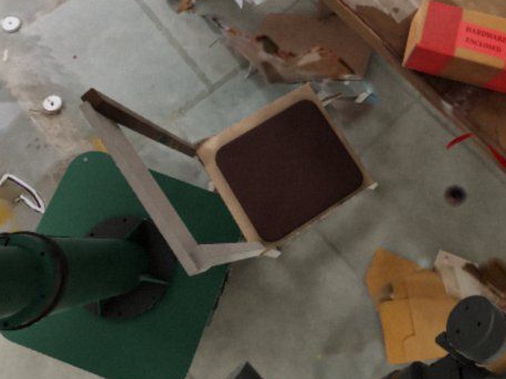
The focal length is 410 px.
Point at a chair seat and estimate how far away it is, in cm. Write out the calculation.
Location: (275, 159)
Edges: (238, 200), (339, 137)
Apparent size = √((339 - 238)² + (200 - 137)²) = 119 px
Physical size ≈ 25.9 cm
Distance from the camera = focal length · physical size / apparent size = 410 · 25.9 / 119 = 89.2 cm
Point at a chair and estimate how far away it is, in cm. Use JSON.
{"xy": [182, 244], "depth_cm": 47.2}
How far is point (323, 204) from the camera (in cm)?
87.0
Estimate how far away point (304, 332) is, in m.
1.252
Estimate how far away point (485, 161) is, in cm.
140.1
